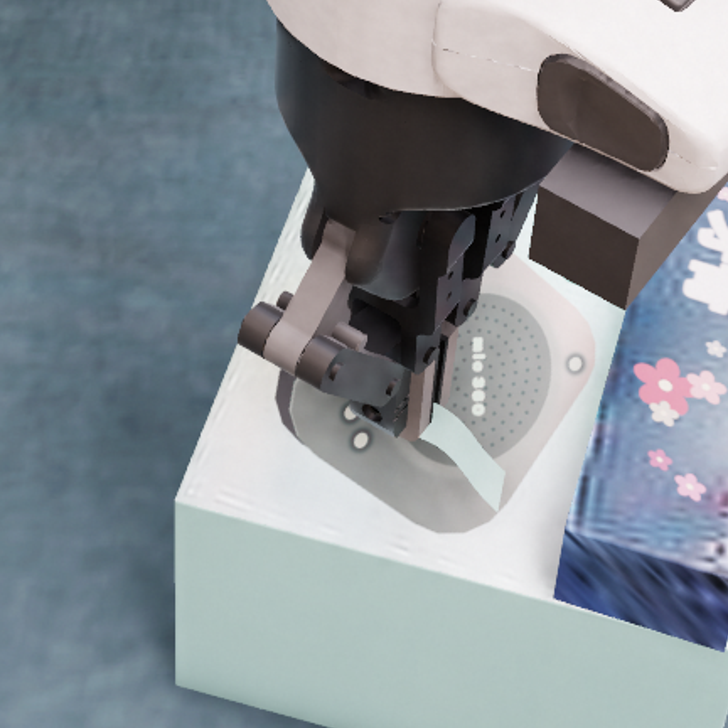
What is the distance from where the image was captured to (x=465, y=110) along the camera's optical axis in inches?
27.23

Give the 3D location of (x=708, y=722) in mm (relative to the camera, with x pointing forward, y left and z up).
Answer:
(867, -96, -100)

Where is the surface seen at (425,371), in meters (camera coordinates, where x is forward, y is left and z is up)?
(0.811, -0.016, -0.002)

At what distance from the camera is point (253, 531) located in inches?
33.68

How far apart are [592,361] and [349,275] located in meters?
0.168

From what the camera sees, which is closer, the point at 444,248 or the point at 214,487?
the point at 444,248

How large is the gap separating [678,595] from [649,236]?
0.586 ft

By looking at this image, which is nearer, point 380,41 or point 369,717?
point 380,41

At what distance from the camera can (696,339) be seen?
33.51 inches

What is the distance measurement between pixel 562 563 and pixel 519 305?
102 mm

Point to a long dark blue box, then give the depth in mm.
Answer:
[664, 385], 842 mm

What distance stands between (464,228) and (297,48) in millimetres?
72

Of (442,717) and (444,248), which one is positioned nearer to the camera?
(444,248)

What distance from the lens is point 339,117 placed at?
705 millimetres

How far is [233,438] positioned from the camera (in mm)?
868

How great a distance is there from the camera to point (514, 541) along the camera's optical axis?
85.2 cm

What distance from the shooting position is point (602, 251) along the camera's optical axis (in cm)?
67.0

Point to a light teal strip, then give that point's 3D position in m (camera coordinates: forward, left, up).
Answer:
(484, 472), at (0.832, -0.032, -0.029)

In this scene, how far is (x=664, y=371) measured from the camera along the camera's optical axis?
84.4 cm
